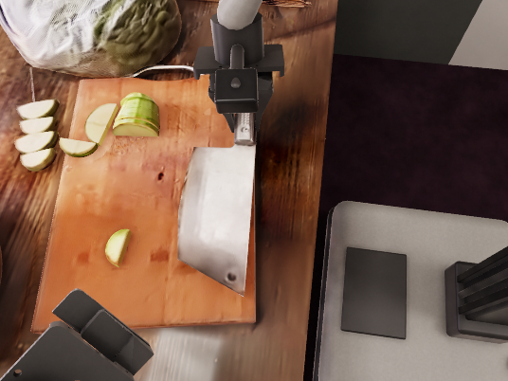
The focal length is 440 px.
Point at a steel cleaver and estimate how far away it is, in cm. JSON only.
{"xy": [224, 191], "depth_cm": 53.1}
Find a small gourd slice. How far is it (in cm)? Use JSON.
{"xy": [90, 148], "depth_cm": 58.8}
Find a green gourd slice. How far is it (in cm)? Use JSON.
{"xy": [93, 124], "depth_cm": 60.3}
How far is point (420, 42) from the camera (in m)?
1.514
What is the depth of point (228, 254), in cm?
49.9
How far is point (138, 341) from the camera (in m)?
0.289
